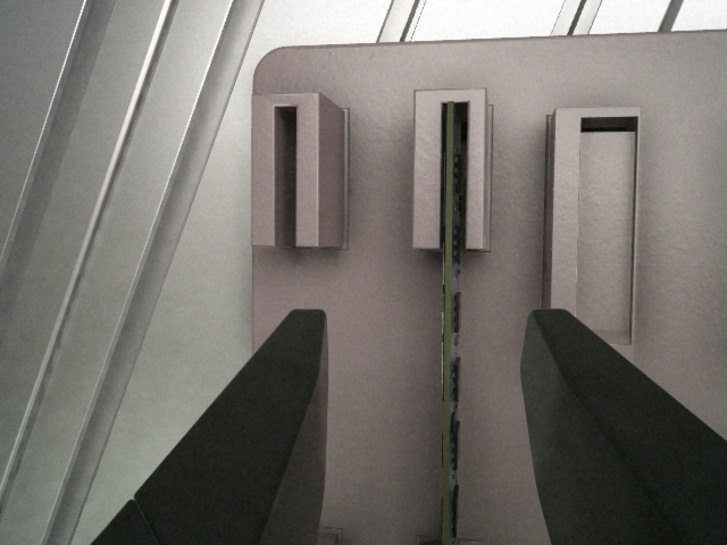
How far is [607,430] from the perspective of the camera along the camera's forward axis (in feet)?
0.205

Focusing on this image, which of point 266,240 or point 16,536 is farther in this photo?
point 16,536

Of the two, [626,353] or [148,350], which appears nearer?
[626,353]

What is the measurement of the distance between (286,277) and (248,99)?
48 mm

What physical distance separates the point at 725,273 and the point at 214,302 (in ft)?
0.414

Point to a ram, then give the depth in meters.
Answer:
(450, 304), 0.147 meters

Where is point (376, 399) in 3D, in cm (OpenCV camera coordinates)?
(0.3, 3.2, 18.2)

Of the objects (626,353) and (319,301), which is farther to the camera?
(319,301)

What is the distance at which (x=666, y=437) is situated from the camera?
0.061 m

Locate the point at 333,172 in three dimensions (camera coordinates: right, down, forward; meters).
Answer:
(-0.007, -0.023, 0.168)

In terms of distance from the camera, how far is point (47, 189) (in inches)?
8.39

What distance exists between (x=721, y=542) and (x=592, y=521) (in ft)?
0.056

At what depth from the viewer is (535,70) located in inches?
6.71

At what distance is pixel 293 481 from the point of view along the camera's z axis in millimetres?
62

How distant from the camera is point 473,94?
0.485 feet

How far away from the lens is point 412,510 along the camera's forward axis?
18.1 centimetres

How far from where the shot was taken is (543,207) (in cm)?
17.2

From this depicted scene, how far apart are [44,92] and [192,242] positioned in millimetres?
60
